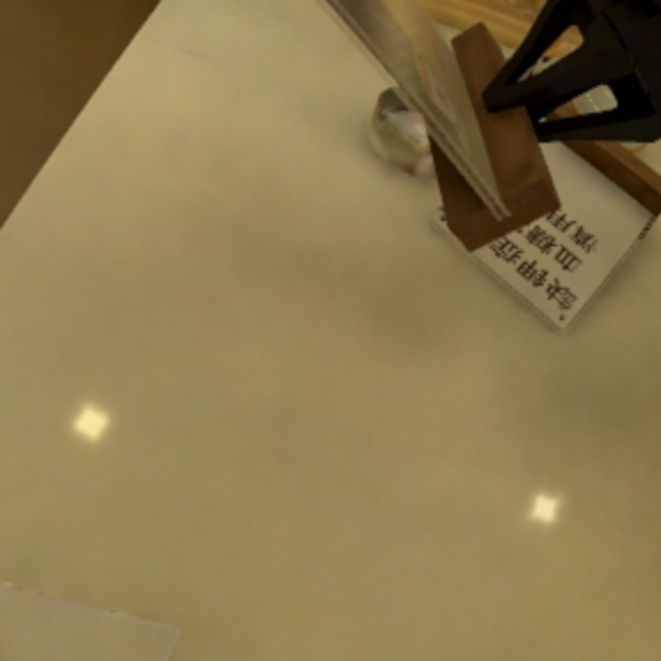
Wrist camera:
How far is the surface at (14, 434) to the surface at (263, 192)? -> About 244 millimetres.
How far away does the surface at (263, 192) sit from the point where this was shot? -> About 503 millimetres.
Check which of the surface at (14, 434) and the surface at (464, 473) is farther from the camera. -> The surface at (464, 473).
